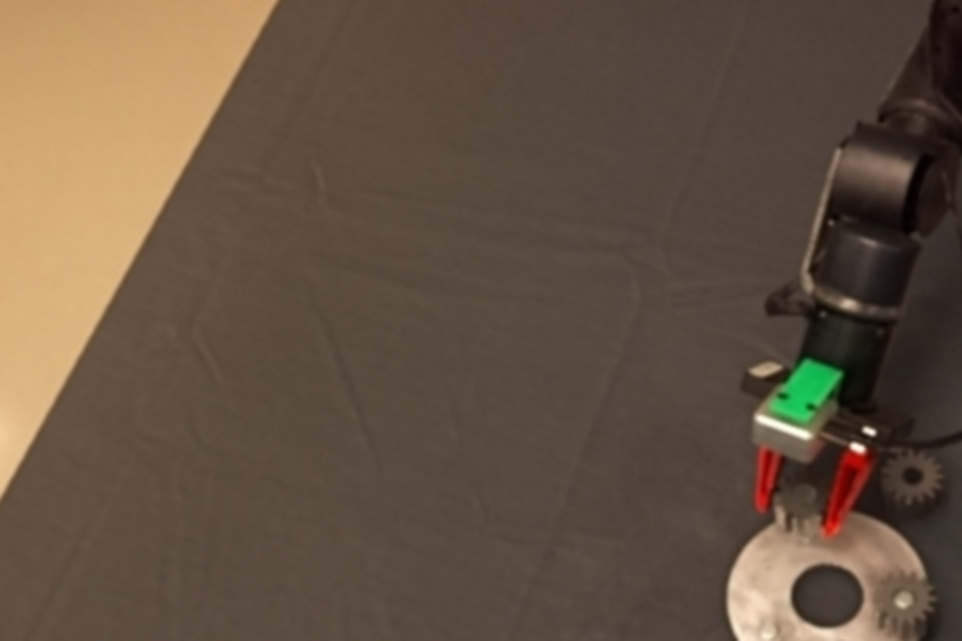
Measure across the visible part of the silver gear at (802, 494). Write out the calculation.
Real size ≈ 4.7 cm
Edges: (794, 536), (807, 469)
Apparent size = √((807 - 794)² + (536 - 469)²) = 68 px
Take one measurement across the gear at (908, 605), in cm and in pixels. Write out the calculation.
Real size ≈ 4.2 cm
Edges: (872, 605), (935, 605)
Apparent size = 935 - 872 = 63 px
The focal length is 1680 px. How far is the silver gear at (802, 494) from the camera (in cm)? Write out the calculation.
Depth = focal length × real size / apparent size = 1680 × 4.7 / 68 = 116.1 cm
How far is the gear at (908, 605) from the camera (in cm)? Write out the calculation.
Depth = focal length × real size / apparent size = 1680 × 4.2 / 63 = 112.0 cm
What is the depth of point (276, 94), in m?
1.515
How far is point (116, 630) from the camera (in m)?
1.265
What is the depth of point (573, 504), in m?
1.246
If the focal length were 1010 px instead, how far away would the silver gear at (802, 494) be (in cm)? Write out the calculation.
Depth = focal length × real size / apparent size = 1010 × 4.7 / 68 = 69.8 cm
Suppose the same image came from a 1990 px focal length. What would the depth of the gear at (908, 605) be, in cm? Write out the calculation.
Depth = focal length × real size / apparent size = 1990 × 4.2 / 63 = 132.7 cm
